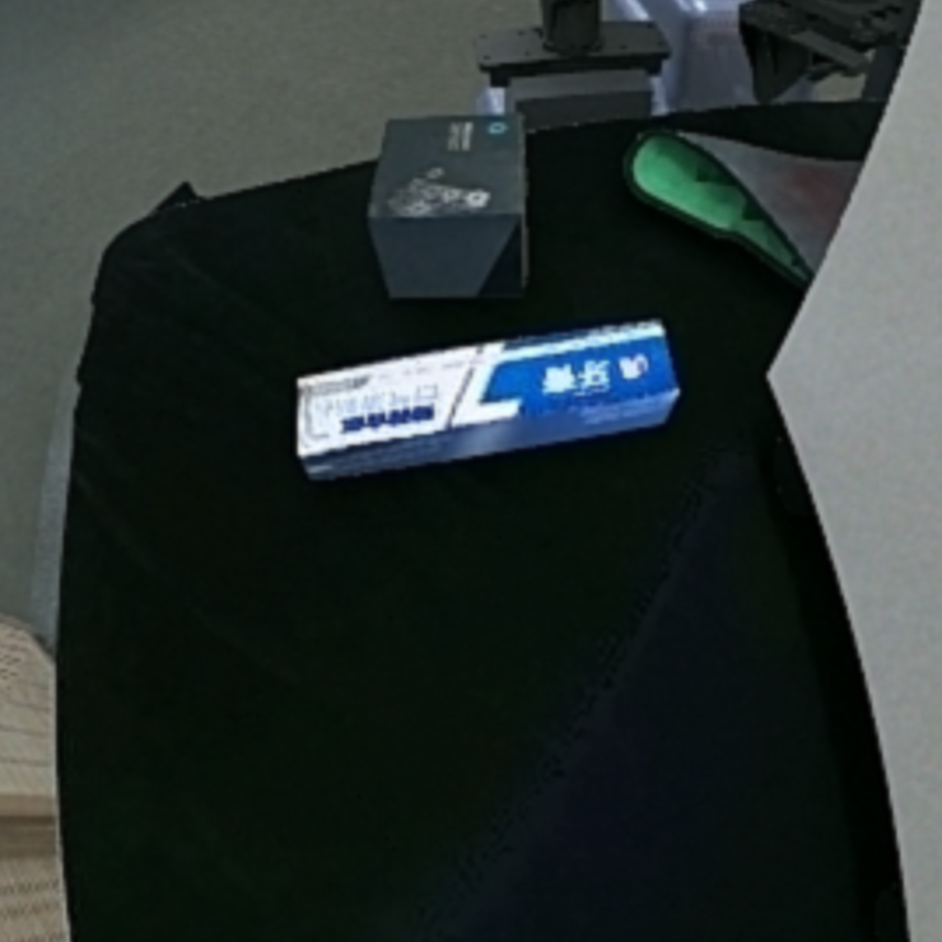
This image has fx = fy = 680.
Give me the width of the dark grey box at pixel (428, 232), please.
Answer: 10.4 centimetres
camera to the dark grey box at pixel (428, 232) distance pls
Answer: 44.0 centimetres
